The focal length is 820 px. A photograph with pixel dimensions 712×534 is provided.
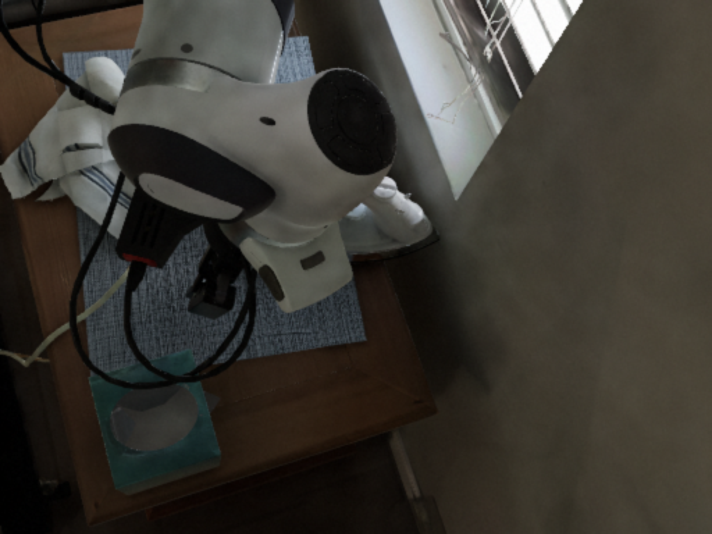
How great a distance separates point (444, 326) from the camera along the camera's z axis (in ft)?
3.723

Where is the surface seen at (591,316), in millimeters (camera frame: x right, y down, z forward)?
(211, 44, 732)

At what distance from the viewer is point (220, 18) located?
0.519 metres

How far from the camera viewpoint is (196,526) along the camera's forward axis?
1492mm

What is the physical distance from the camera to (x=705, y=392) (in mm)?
600

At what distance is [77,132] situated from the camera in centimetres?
98.1

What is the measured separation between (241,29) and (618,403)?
45.8 centimetres

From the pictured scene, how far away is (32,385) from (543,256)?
1104 millimetres

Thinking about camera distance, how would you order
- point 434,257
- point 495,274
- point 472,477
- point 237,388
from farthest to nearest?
point 472,477 > point 434,257 > point 237,388 > point 495,274

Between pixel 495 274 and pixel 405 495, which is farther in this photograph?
pixel 405 495

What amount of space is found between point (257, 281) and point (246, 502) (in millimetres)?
655

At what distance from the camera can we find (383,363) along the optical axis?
1008 millimetres

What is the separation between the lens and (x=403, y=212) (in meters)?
0.978

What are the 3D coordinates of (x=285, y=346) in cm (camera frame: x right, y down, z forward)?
(-8.6, 9.7, 99.8)

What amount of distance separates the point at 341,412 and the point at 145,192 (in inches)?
20.08

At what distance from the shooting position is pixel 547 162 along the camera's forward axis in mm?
736

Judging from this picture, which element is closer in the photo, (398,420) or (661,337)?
(661,337)
